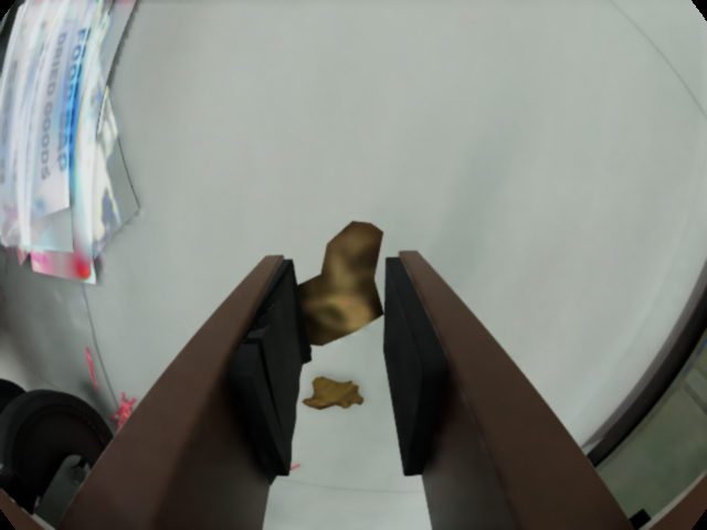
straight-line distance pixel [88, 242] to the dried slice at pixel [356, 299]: 0.238 m
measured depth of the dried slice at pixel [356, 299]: 0.071 m
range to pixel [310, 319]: 0.070 m
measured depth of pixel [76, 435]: 0.196 m
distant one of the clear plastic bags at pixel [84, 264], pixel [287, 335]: the clear plastic bags at pixel [84, 264]
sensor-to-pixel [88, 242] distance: 0.171 m
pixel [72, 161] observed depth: 0.144 m
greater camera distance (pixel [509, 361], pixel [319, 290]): pixel [319, 290]
